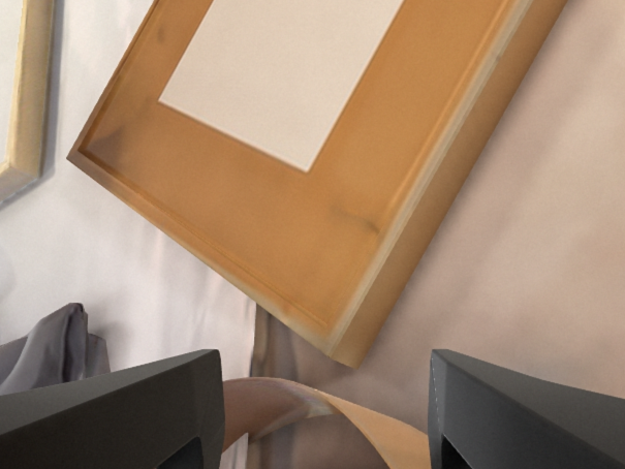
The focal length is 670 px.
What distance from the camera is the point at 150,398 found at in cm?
6.8

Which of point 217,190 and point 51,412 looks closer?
point 51,412

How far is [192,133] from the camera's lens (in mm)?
281

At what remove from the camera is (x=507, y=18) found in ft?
0.663

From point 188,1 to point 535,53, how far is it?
0.568ft

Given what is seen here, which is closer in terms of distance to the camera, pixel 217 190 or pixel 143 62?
pixel 217 190

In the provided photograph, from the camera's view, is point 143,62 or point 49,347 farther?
point 143,62

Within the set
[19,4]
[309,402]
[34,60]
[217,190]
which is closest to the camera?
[309,402]

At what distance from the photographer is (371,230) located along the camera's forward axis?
0.209m

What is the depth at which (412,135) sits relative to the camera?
8.34 inches

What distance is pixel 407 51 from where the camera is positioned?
0.225m

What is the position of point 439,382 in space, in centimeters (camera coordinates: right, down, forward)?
(1.7, 2.0, 8.7)

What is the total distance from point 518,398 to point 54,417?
3.6cm

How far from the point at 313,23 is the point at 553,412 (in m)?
0.231

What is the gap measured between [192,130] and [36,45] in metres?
0.184

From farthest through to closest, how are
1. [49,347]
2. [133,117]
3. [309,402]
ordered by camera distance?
[133,117] → [49,347] → [309,402]

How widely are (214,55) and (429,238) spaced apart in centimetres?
13.6

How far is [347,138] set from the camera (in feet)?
0.748

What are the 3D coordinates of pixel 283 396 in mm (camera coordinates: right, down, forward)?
(-8, 47, 193)

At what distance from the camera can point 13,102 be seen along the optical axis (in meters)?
0.384

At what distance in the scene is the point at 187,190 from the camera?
0.888ft

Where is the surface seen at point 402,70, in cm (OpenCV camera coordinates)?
(3.0, -5.5, 22.3)

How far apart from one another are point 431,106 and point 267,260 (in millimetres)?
76
